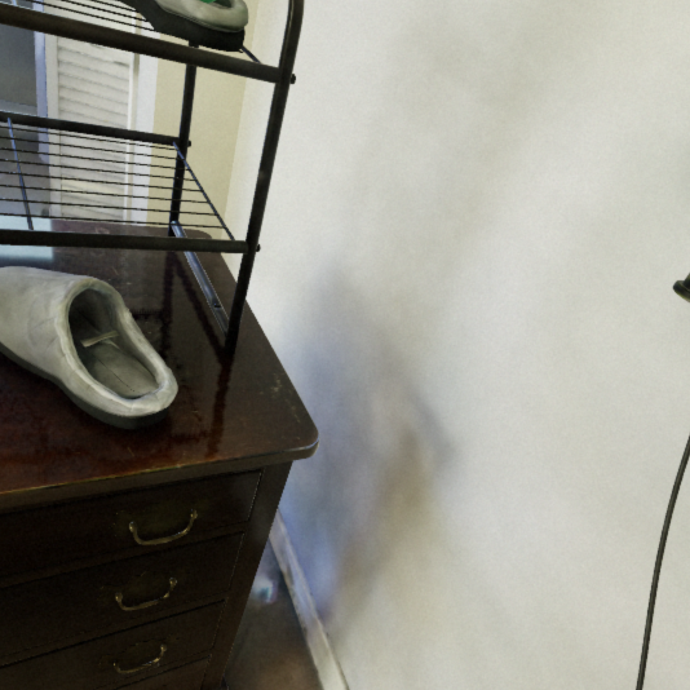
(1) Give the depth of the spot at 125,131 relative to the camera. No need to be exact. Spell it out.
Solution: Seventy-eight centimetres
(2) Any idea how far the spot at 125,131 is from the dresser drawer located at 41,684? No need to be exact. Spell it out.
Solution: Seventy-two centimetres
(3) Is the dresser drawer located at 41,684 in excess of 40 centimetres from the lens? Answer yes or no.
Solution: Yes
(4) The spot at 89,305 further away than the spot at 253,567? Answer yes or no.
Solution: No
(5) depth of the spot at 142,686
No need to be exact. Spell it out.
Solution: Eighty-four centimetres
(6) what is distance of the spot at 49,292 to the camera
No need to be exact. Spell it out.
Solution: Fifty-eight centimetres
